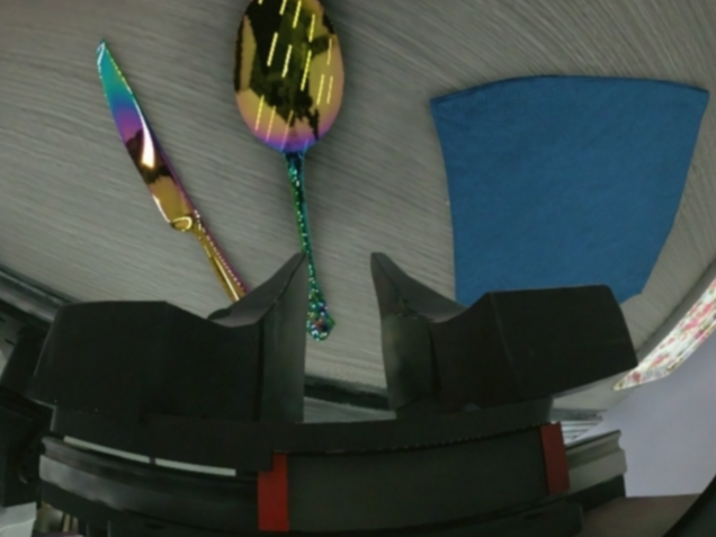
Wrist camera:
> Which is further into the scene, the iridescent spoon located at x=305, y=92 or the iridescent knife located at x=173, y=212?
The iridescent knife.
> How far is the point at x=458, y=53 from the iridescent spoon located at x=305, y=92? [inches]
2.6 in.
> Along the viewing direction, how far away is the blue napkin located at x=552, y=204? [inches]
6.8 in.
